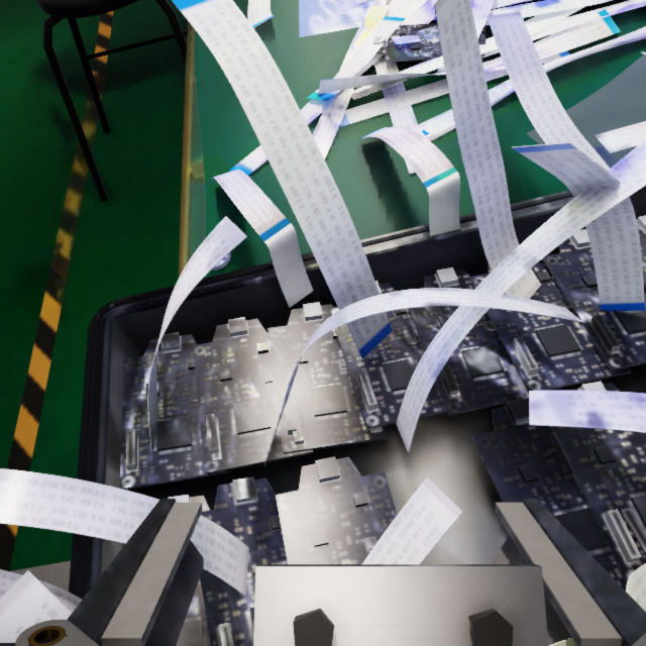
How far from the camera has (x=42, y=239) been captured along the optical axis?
1715 millimetres

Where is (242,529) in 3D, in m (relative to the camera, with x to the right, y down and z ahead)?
(-0.028, 0.072, 0.227)

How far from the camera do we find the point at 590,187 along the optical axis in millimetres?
206

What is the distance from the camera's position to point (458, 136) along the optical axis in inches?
8.02

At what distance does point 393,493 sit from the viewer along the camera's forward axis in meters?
0.243

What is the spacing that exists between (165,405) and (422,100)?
0.803ft

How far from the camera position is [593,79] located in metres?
0.381

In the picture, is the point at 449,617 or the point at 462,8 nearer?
the point at 449,617

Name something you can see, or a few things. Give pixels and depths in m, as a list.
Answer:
- white flat cable (431,94): 0.394 m
- black stool (87,8): 1.407 m
- white strip (354,65): 0.415 m
- electronic components (558,309): 0.205 m

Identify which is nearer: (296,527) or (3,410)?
(296,527)

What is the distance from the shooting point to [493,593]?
6.1 centimetres

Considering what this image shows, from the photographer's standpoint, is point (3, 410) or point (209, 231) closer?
point (209, 231)

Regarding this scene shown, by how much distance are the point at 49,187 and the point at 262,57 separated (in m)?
1.856

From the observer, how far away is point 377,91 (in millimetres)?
409

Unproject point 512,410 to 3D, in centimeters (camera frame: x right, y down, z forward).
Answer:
(7.0, 3.2, 24.0)

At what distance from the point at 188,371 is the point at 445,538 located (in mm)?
123

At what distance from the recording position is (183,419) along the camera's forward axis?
0.258 meters

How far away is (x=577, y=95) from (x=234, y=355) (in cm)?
25.4
